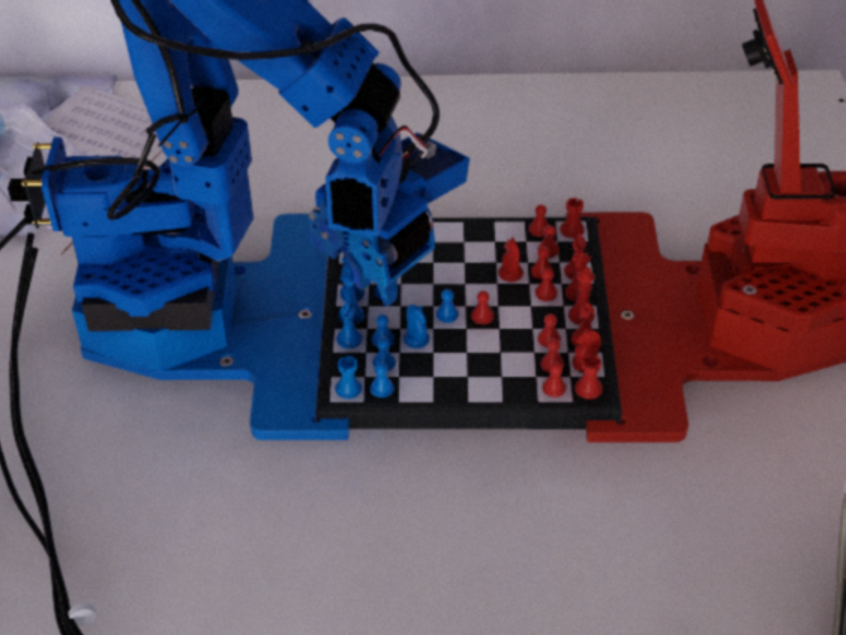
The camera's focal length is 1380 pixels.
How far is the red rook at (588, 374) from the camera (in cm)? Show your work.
Physical span ≈ 2.9 cm
Edge pixels: (588, 354), (588, 398)
Span in the image = 398 − 354 = 44 px
Depth = focal length × physical span / span in the image = 1380 × 2.9 / 44 = 91.0 cm
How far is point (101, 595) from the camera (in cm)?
79.2
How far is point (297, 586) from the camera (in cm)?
79.2
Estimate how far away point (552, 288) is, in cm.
92.1
